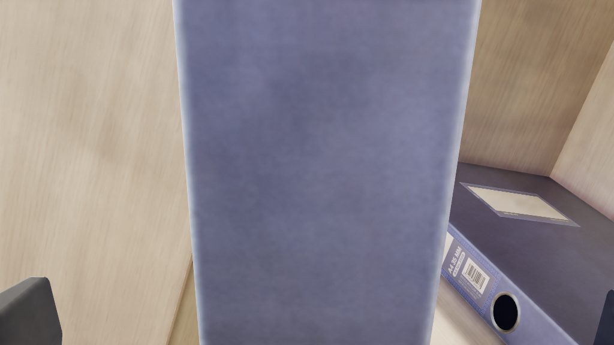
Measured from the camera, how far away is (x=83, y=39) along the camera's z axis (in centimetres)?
56.7

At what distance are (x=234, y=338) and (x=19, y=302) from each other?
0.032 m

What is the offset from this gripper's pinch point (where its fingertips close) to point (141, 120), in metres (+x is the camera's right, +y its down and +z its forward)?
(-0.141, -0.066, 0.480)

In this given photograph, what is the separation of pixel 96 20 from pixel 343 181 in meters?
0.516

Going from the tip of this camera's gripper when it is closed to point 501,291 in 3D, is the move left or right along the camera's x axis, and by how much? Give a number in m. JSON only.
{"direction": "right", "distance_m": 0.130}

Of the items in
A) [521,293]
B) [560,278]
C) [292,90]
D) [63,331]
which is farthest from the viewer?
[63,331]

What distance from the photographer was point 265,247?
0.317ft

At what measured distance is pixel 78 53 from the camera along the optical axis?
0.571 m

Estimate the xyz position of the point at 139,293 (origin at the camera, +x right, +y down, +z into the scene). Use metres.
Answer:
(-0.155, 0.112, 0.662)

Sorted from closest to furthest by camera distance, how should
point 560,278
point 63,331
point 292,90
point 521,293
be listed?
1. point 292,90
2. point 521,293
3. point 560,278
4. point 63,331

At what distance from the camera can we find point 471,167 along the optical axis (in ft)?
2.345

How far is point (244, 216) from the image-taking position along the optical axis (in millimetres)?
94

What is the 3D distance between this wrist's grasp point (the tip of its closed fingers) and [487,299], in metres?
0.410

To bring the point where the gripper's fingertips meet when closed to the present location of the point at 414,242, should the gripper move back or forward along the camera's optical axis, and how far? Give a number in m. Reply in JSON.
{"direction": "back", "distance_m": 0.023}

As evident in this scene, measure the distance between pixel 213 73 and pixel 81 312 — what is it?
0.628m

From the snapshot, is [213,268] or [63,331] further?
[63,331]

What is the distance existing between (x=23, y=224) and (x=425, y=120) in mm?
598

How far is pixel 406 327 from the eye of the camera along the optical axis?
103 mm

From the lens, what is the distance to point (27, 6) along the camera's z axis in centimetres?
55.3

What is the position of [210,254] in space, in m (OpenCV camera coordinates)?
(-0.013, 0.011, 0.098)

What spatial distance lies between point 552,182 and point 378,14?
28.50 inches

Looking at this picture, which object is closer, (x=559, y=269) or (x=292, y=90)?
(x=292, y=90)

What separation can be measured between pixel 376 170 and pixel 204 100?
0.023m

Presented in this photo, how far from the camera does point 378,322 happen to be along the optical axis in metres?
0.103

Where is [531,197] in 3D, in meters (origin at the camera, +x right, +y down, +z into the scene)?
(0.214, 0.024, 0.683)

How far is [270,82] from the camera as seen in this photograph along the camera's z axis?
0.084 meters

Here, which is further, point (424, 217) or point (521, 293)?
point (521, 293)
